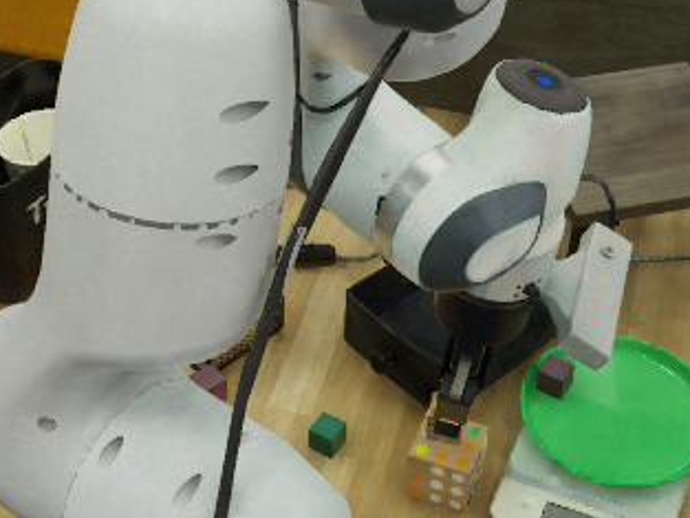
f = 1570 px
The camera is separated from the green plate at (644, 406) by 1.4 metres.
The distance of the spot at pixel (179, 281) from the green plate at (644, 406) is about 0.8 metres.
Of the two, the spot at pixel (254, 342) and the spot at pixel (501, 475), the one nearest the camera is the spot at pixel (254, 342).
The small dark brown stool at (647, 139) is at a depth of 1.5 metres.
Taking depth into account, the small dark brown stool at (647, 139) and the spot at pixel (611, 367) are 0.2 metres apart.
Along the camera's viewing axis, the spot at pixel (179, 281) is 0.7 metres out.
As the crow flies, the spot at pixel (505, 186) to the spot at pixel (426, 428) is 0.3 metres.
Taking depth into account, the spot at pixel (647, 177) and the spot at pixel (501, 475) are 0.3 metres apart.
